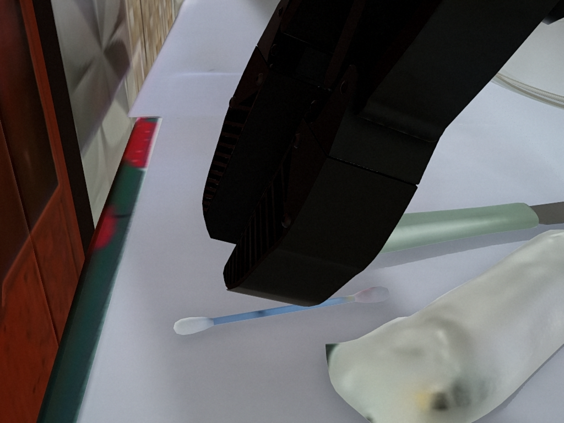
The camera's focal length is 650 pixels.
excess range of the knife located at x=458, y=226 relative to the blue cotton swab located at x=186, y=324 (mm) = 45
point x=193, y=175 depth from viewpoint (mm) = 316
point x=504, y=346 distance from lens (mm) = 211
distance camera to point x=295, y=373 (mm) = 214
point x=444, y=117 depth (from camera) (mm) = 152
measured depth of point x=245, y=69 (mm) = 217
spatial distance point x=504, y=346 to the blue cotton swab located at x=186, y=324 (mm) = 106
